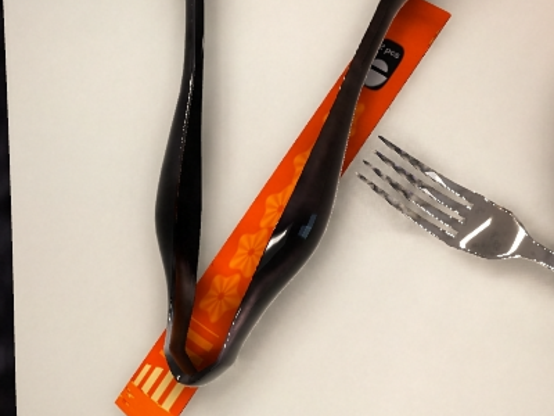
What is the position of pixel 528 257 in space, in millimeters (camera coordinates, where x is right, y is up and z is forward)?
(97, -19, 244)

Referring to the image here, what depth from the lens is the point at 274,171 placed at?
0.936ft

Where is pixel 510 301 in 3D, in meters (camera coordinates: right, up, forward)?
(0.094, -0.038, 0.253)

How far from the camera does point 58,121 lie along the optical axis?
0.317 meters

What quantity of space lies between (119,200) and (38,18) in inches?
4.26

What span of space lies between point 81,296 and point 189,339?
0.057m

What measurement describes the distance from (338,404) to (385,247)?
2.63 inches

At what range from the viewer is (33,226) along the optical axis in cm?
30.7

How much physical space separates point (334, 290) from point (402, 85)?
9.4 centimetres

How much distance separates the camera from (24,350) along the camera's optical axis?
0.963 ft

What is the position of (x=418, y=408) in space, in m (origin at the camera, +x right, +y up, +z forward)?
(0.056, -0.079, 0.252)

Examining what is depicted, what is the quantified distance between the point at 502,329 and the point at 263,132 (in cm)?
13.3

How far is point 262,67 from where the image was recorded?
30.1 centimetres

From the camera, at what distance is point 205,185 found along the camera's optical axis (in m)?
0.293

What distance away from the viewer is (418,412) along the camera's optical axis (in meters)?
0.251

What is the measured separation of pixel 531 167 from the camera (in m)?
0.264

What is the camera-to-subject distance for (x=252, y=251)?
27.6 cm

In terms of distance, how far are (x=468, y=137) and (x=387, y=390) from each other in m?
0.111
